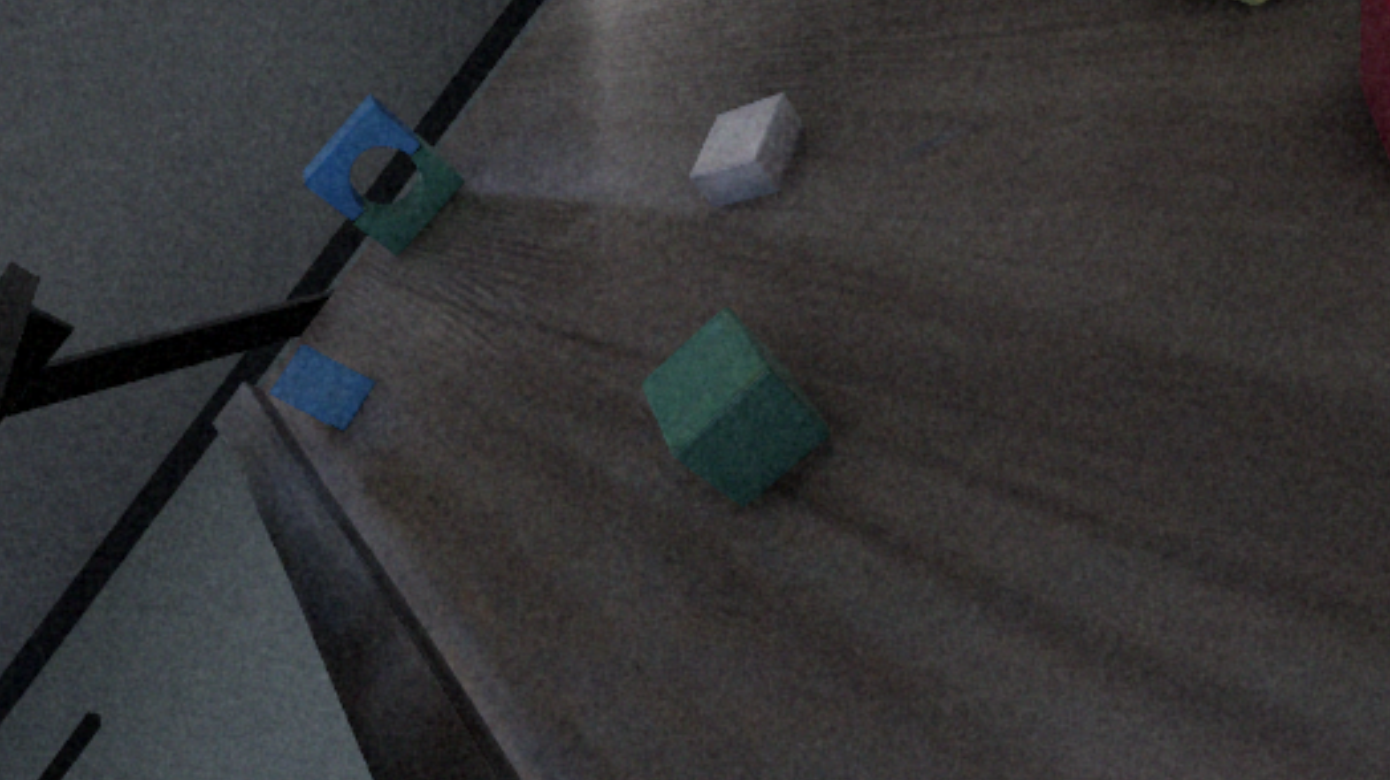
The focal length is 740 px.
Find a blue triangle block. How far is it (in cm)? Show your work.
Pixel: (330, 396)
Edges: (286, 369), (360, 408)
Apparent size = √((360 − 286)² + (408 − 369)²) = 84 px
Physical size ≈ 4.1 cm
Distance = focal length × physical size ÷ apparent size = 740 × 4.1 ÷ 84 = 36.1 cm
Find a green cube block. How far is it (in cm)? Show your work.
Pixel: (752, 407)
Edges: (676, 352), (785, 472)
Apparent size = √((785 − 676)² + (472 − 352)²) = 162 px
Physical size ≈ 4.0 cm
Distance = focal length × physical size ÷ apparent size = 740 × 4.0 ÷ 162 = 18.3 cm
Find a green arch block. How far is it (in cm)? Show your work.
Pixel: (404, 218)
Edges: (371, 236), (442, 157)
Apparent size = √((442 − 371)² + (236 − 157)²) = 106 px
Physical size ≈ 6.2 cm
Distance = focal length × physical size ÷ apparent size = 740 × 6.2 ÷ 106 = 43.3 cm
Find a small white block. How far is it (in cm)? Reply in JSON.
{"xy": [738, 155], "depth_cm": 24.1}
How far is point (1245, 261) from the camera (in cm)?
14.3
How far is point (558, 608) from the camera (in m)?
0.212
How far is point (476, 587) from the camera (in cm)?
24.1
